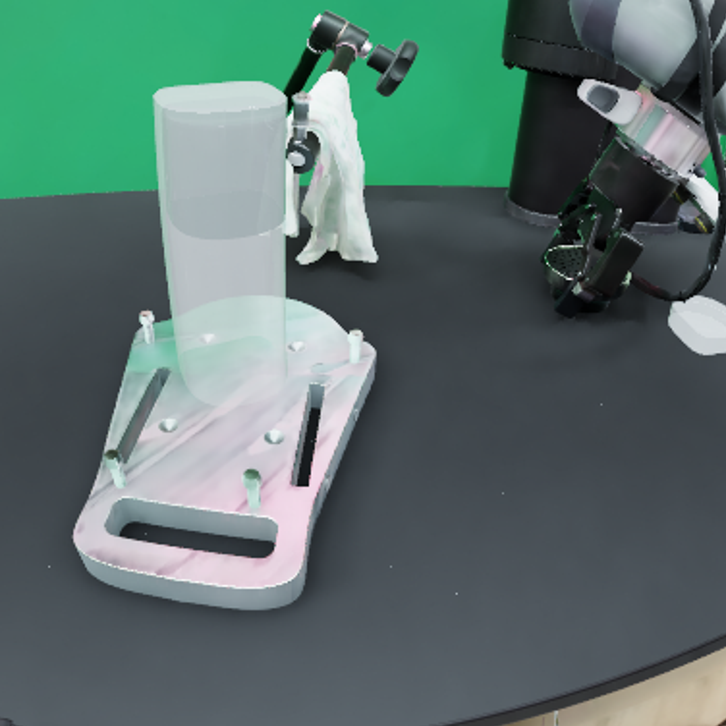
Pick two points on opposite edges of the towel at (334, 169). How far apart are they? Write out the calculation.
Actual size ~ 18.5 cm
Opposite edges: (332, 71), (337, 250)
Size in the image = sqrt((337 - 332)**2 + (250 - 71)**2) = 179 px
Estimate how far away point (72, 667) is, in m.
0.224
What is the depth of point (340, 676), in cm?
24.8
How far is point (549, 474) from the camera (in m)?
0.384
